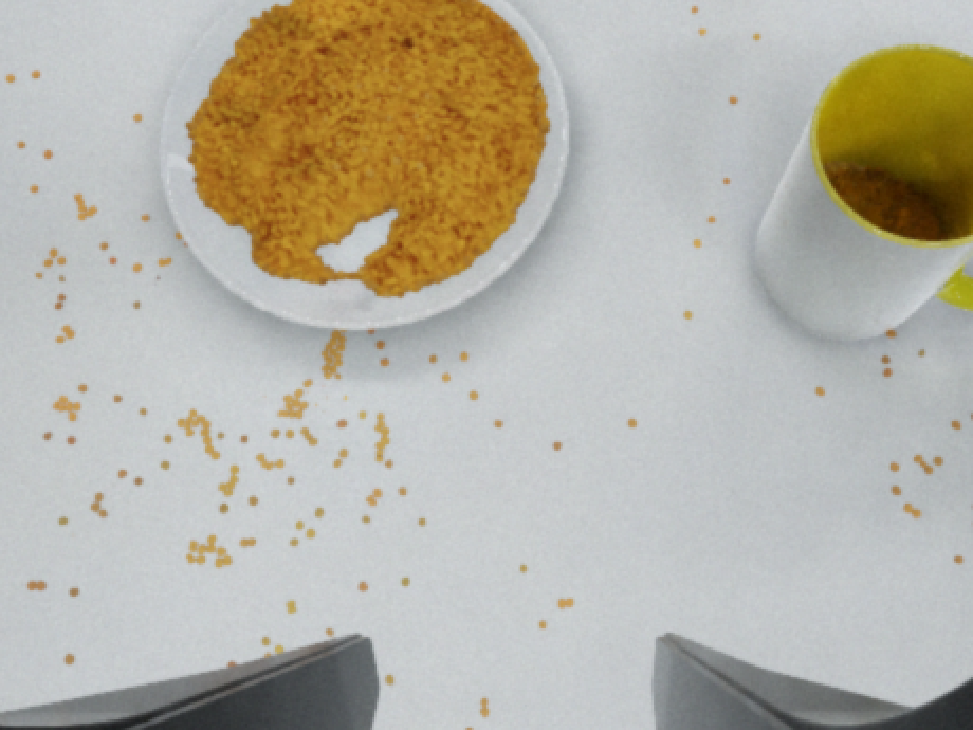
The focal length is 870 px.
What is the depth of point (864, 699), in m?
0.069
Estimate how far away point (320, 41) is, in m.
0.417
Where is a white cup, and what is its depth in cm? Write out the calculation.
Location: (855, 267)
Endpoints: (885, 48), (930, 293)
Size in pixels = sqrt((930 - 885)^2 + (293 - 48)^2) = 249 px
Real size: about 9.3 cm
Distance from the camera = focal length * real size / size in pixels = 870 * 9.3 / 249 = 32.5 cm
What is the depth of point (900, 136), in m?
0.372
